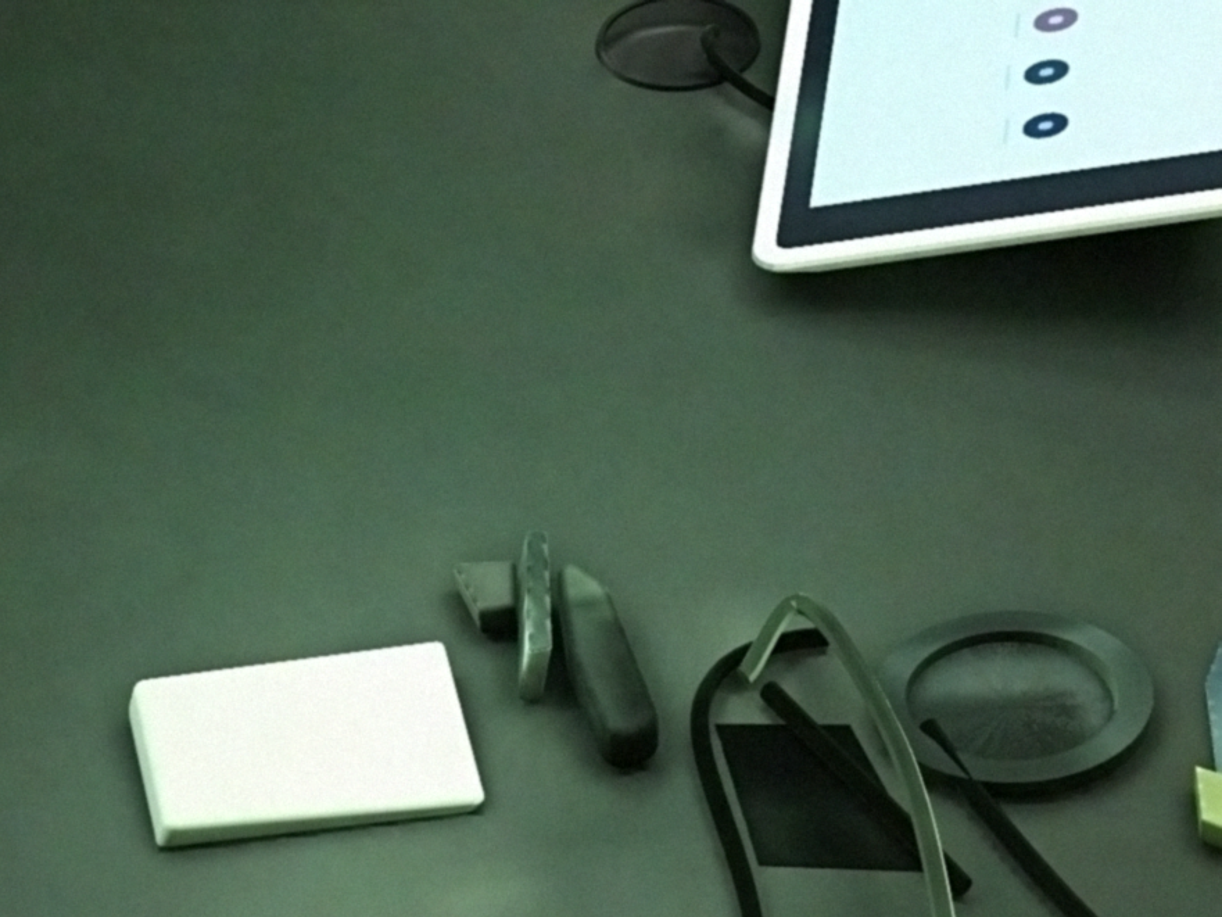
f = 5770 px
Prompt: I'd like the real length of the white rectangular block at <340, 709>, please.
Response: 10 centimetres

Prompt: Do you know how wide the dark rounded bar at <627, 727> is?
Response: 2 centimetres

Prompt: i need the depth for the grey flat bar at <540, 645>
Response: 174 centimetres

